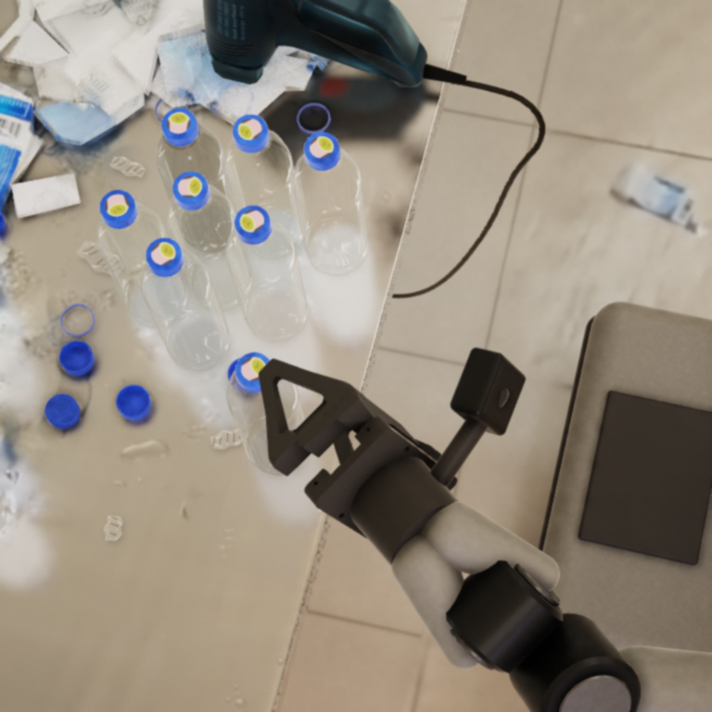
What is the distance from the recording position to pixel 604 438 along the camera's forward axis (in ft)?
7.079

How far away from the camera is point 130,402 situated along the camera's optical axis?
4.882ft

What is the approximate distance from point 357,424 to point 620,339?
4.042 ft

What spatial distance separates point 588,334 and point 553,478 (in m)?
0.206

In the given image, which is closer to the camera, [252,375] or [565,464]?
[252,375]

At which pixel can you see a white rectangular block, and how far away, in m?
(44, 196), 1.554 m

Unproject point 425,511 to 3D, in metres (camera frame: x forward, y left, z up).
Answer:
(1.010, -0.041, -0.092)

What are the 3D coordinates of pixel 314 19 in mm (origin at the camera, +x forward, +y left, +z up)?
(1504, 36, 295)

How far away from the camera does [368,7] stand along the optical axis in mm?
1473

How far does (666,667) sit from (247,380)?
401 millimetres

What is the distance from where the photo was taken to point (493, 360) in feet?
3.385

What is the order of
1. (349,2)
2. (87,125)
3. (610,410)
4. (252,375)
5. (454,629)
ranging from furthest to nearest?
(610,410)
(87,125)
(349,2)
(252,375)
(454,629)

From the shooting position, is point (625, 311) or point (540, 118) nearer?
point (540, 118)

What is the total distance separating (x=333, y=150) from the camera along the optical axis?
1336mm

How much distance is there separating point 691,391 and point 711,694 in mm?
1180

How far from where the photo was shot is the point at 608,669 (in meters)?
0.994

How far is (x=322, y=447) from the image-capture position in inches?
40.43

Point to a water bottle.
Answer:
[264, 268]

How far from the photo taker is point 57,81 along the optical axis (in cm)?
159.5
